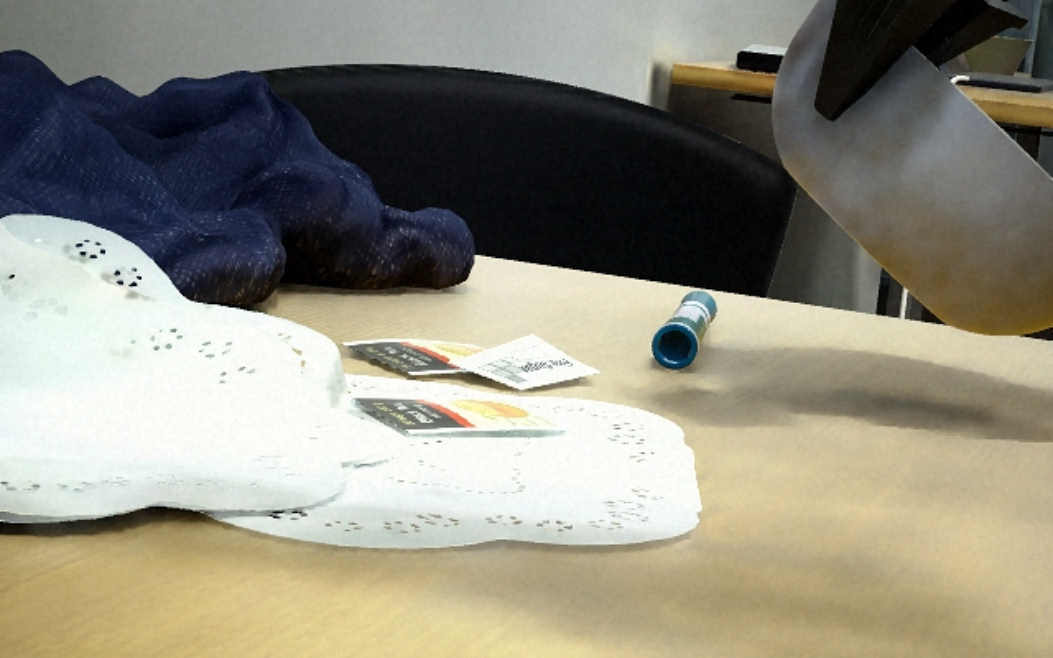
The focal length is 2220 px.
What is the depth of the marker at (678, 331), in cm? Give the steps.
Physical size ≈ 2.0 cm
Edges: (666, 320), (698, 350)
Apparent size = sqrt((698 - 666)^2 + (350 - 320)^2) = 44 px
Depth = focal length * physical size / apparent size = 2220 * 2.0 / 44 = 100.9 cm
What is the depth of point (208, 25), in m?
1.909
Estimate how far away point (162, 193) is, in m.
0.994
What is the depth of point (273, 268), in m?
0.955
